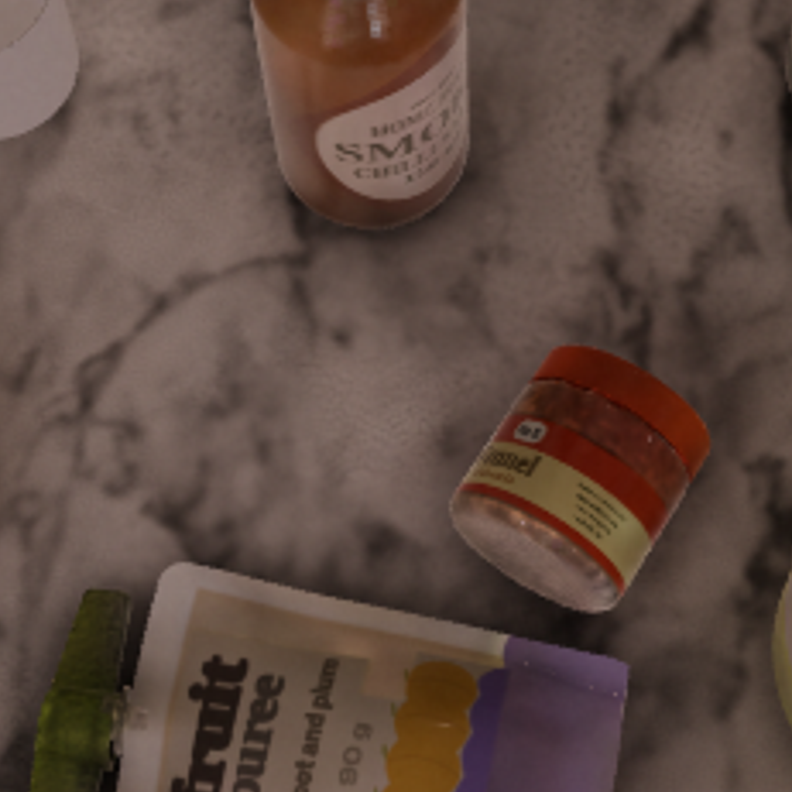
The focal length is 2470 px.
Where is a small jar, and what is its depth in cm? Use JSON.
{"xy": [564, 457], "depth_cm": 55.2}
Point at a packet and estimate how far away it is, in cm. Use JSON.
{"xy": [344, 697], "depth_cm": 55.3}
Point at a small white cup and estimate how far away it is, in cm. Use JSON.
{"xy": [5, 60], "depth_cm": 59.4}
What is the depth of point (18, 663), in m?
0.584
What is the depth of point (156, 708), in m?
0.562
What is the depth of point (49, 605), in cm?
58.9
